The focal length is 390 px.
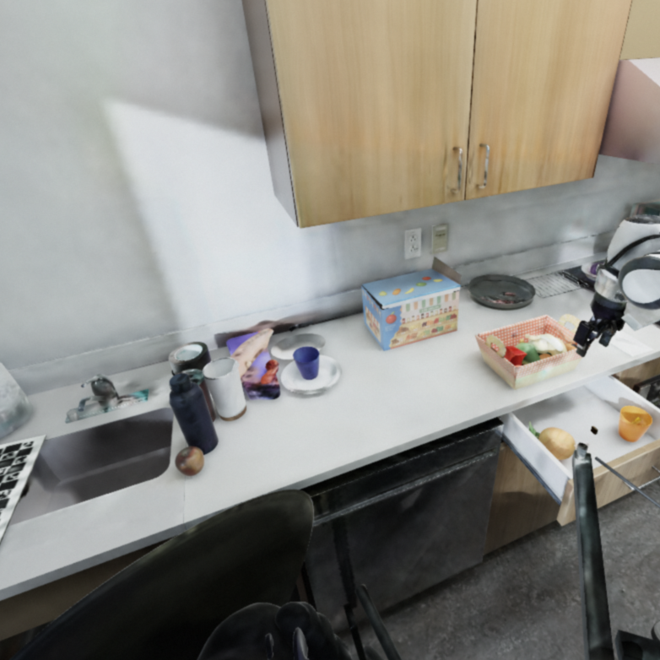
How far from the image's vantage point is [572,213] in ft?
5.19

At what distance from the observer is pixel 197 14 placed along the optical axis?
3.088 feet

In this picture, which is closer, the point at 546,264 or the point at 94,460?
the point at 94,460

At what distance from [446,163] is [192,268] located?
0.83 meters

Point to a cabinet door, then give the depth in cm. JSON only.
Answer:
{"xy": [551, 132], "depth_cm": 95.3}

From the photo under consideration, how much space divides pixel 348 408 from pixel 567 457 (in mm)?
601

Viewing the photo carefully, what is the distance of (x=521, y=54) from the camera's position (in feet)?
2.72

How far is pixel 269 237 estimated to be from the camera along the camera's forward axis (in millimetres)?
1284

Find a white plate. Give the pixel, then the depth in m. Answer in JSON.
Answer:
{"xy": [300, 385], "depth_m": 1.211}

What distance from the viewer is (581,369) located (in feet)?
3.66

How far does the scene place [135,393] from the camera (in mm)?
1259

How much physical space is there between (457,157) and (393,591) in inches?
53.10

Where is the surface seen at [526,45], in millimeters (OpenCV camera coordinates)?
(462, -671, 823)

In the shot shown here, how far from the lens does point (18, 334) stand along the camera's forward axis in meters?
1.24

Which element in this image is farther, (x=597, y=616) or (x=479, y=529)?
(x=479, y=529)

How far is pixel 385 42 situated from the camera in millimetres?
751

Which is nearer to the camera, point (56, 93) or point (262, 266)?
point (56, 93)

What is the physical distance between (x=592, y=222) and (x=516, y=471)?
1.18 meters

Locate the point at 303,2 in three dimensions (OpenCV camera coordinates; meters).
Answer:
(-0.049, -0.615, 0.686)
